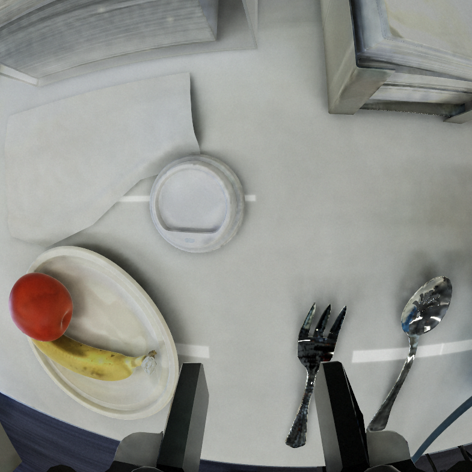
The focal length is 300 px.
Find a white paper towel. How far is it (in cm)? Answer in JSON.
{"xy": [133, 123], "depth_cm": 27.4}
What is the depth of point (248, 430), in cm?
30.1
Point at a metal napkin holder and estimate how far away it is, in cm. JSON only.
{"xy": [343, 73], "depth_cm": 18.4}
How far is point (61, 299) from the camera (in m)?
0.264
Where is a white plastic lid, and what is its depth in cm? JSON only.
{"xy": [181, 216], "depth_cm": 26.6}
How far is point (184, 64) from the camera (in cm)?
26.6
